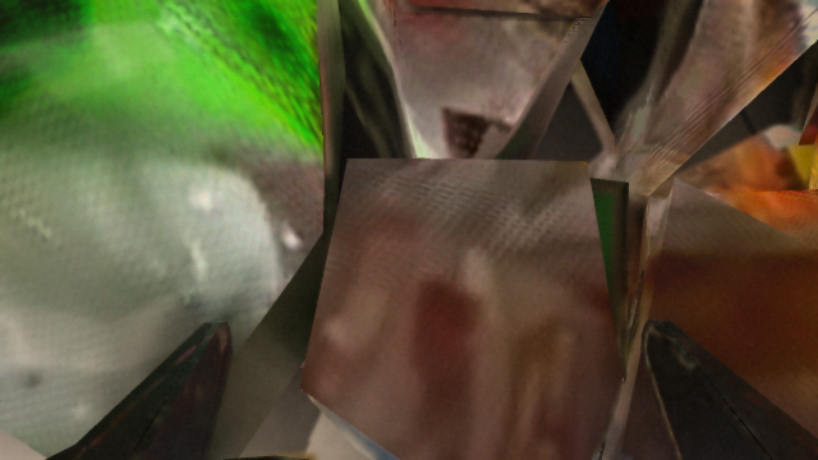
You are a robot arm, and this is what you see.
1. Please report the distance between the lens and the small brownish packet at pixel (460, 300). Answer in a sentence.
Measured from the camera, the small brownish packet at pixel (460, 300) is 10.1 cm away.
2. Going 0.9 cm along the direction the fingers point: short of point (414, 203) still? Answer yes or no.
Yes.
3. Does the end effector need a leftward or rightward shift to align with point (51, 46)? Answer in a sentence.
Point (51, 46) is positioned to the gripper's left.
4. Using the camera on my hand, how far up or down is point (162, 143) from where I point? Answer in a sentence.
From the hand camera's perspective, point (162, 143) is offset from the gripper centerline by 2.3 cm up.
5. Tell me the sideways offset of the small brownish packet at pixel (460, 300) relative to the end effector. Answer in a sentence.
With respect to the gripper tips, the lateral displacement of the small brownish packet at pixel (460, 300) is 0.4 cm right.
